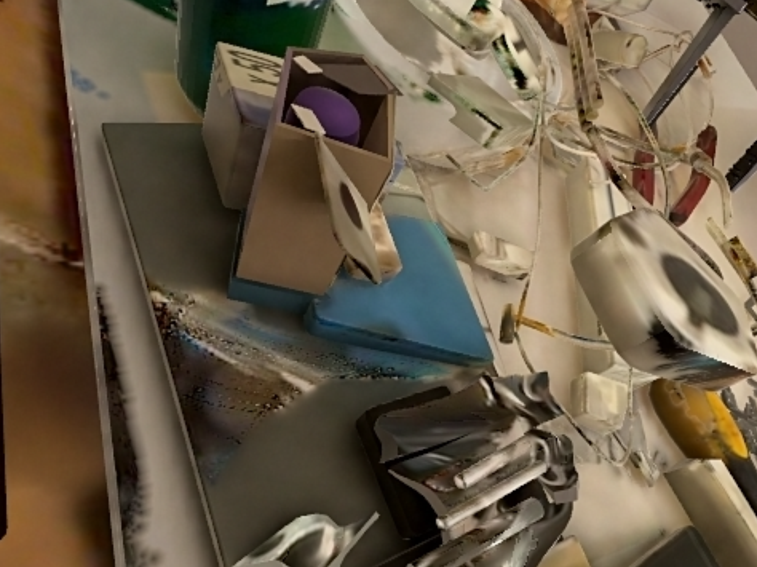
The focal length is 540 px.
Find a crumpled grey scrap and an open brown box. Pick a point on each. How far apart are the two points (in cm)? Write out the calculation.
Crumpled grey scrap: pixel (513, 387), depth: about 22.2 cm
Open brown box: pixel (285, 211), depth: about 17.0 cm
Offset across the image: about 9.9 cm
Depth offset = 22.2 - 17.0 = 5.2 cm
Distance = sqrt(offset across the image^2 + depth offset^2) = sqrt(9.9^2 + 5.2^2) = 11.2 cm
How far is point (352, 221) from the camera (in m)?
0.149
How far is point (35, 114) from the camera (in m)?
0.117
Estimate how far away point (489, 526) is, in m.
0.179
